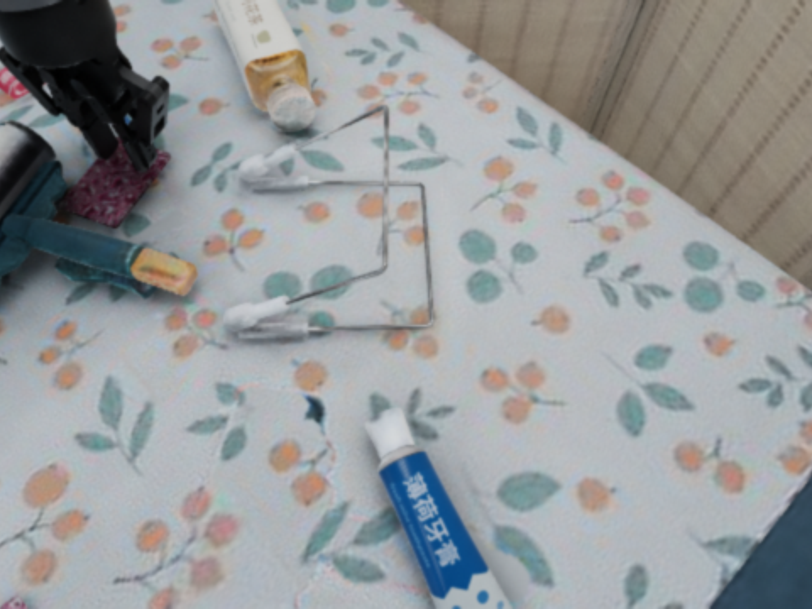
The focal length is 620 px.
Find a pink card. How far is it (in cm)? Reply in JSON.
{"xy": [122, 181], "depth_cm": 53.5}
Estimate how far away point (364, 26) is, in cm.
65.1
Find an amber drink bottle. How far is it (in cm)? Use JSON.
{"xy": [285, 58], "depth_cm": 54.9}
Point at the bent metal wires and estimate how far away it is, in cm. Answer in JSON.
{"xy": [256, 168], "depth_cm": 52.3}
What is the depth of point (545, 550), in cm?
40.6
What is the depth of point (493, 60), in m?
0.955
